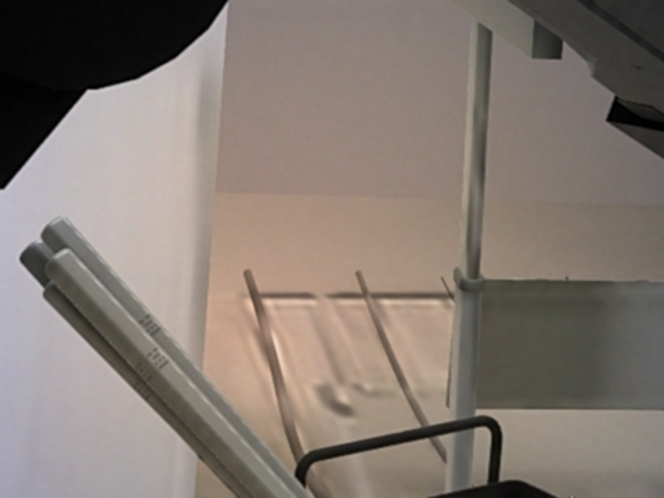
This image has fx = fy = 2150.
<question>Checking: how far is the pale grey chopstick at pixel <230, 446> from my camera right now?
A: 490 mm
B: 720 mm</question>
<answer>A</answer>
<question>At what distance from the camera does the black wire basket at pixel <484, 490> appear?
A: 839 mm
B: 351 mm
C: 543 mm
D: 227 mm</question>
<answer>C</answer>
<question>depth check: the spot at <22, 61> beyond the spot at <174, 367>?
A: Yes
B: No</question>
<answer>B</answer>
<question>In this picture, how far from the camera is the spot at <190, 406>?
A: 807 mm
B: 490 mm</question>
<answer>B</answer>
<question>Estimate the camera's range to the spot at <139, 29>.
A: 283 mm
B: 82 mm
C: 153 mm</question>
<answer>A</answer>
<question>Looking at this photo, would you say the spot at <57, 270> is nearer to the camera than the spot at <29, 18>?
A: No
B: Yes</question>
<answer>A</answer>
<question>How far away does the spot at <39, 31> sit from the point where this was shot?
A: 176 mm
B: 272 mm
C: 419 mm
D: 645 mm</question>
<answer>B</answer>
